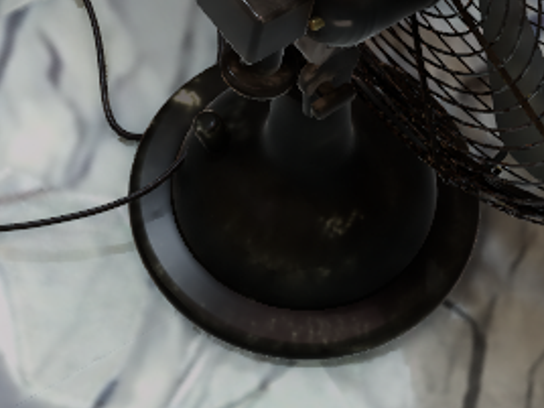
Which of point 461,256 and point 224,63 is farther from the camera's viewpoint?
point 461,256

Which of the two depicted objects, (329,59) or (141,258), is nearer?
(329,59)

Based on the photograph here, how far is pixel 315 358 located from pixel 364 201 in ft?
0.352

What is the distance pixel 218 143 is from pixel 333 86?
0.453 feet

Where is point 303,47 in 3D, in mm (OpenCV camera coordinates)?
(19, -94, 2336)

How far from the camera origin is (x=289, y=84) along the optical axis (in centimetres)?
228.8

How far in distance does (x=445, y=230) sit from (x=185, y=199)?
172mm

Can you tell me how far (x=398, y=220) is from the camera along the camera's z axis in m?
2.505

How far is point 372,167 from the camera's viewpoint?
250.1 centimetres

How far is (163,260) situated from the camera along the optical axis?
2531 mm

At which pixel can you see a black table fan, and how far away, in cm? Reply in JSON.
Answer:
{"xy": [297, 157], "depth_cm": 246.1}

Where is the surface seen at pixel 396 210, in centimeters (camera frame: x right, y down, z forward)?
(8.0, 0.4, 250.4)

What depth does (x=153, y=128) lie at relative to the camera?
101.46 inches

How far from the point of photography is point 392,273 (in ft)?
8.262

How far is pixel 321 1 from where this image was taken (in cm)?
222.8

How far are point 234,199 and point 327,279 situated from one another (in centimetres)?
7.9

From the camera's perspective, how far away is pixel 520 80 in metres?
2.359
